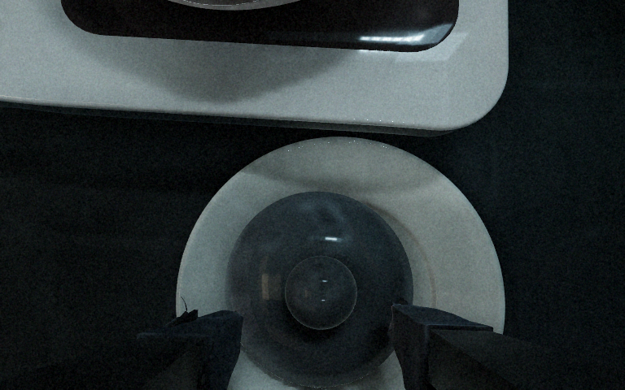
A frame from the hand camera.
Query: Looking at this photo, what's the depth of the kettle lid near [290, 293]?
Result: around 115 millimetres
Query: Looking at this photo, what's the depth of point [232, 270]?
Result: around 134 millimetres
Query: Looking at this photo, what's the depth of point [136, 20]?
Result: around 123 millimetres
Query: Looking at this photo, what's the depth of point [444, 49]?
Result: around 121 millimetres
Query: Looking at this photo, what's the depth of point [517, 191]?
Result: around 149 millimetres
